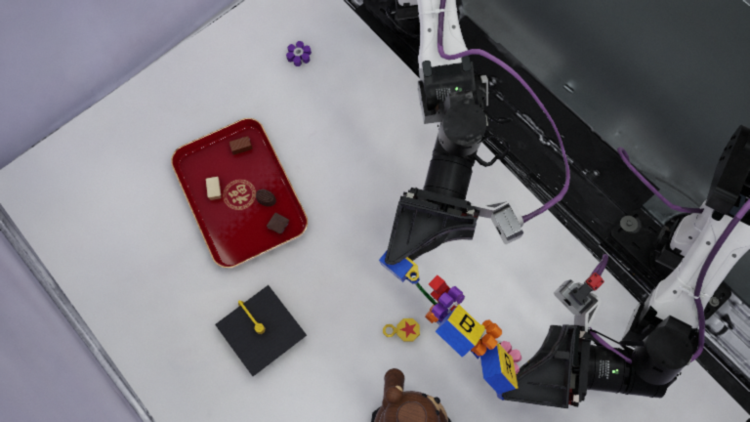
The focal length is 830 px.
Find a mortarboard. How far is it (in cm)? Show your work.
Position in the image: (268, 316)
Endpoints: (238, 301), (280, 356)
Span in pixels = √((280 − 238)² + (356 − 301)²) = 69 px
True span ≈ 11.1 cm
Distance = focal length × true span ÷ span in pixels = 830 × 11.1 ÷ 69 = 133.5 cm
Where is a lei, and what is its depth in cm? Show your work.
Position in the image: (467, 335)
Endpoints: (432, 292), (517, 382)
Span in pixels = √((517 − 432)² + (382 − 292)²) = 124 px
True span ≈ 14.8 cm
Distance = focal length × true span ÷ span in pixels = 830 × 14.8 ÷ 124 = 99.1 cm
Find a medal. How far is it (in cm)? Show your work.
Position in the image: (406, 326)
Endpoints: (382, 330), (419, 330)
Span in pixels = 419 − 382 = 37 px
True span ≈ 5.8 cm
Distance = focal length × true span ÷ span in pixels = 830 × 5.8 ÷ 37 = 130.1 cm
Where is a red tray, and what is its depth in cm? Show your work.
Position in the image: (229, 226)
Endpoints: (192, 213), (285, 170)
Span in pixels = √((285 − 192)² + (213 − 170)²) = 102 px
True span ≈ 16.9 cm
Distance = focal length × true span ÷ span in pixels = 830 × 16.9 ÷ 102 = 137.5 cm
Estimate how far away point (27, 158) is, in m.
1.449
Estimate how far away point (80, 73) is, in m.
1.419
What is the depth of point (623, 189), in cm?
138.7
